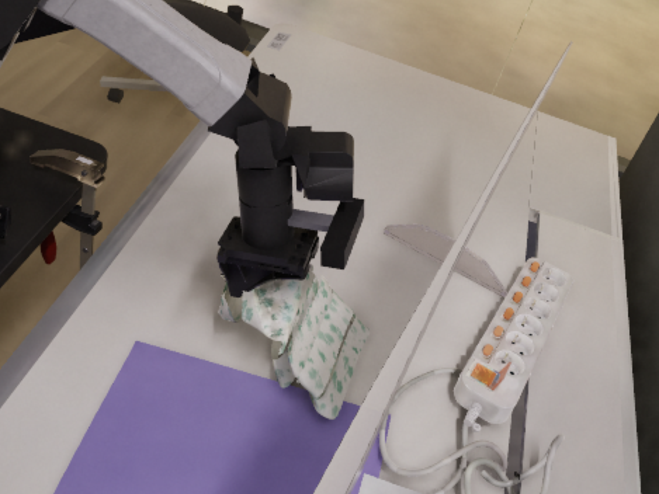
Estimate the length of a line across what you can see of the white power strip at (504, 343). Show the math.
Actual span ≈ 7.3 cm
Opposite edges: (484, 334), (536, 359)
Span in the image = √((536 - 484)² + (359 - 334)²) = 58 px
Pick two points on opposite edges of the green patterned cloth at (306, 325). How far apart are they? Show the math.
Actual span ≈ 11.2 cm
Opposite edges: (272, 356), (340, 297)
Span in the image = √((340 - 272)² + (356 - 297)²) = 90 px
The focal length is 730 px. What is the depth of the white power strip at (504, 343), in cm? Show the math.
Depth = focal length · actual span / span in the image = 730 · 7.3 / 58 = 91.9 cm
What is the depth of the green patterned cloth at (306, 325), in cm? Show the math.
Depth = focal length · actual span / span in the image = 730 · 11.2 / 90 = 90.8 cm
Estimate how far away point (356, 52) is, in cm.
156.1
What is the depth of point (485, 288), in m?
1.108
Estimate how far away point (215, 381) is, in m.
0.871
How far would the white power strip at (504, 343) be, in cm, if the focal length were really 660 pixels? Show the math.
Depth = focal length · actual span / span in the image = 660 · 7.3 / 58 = 83.1 cm
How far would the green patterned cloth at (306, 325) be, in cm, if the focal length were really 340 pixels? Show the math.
Depth = focal length · actual span / span in the image = 340 · 11.2 / 90 = 42.3 cm
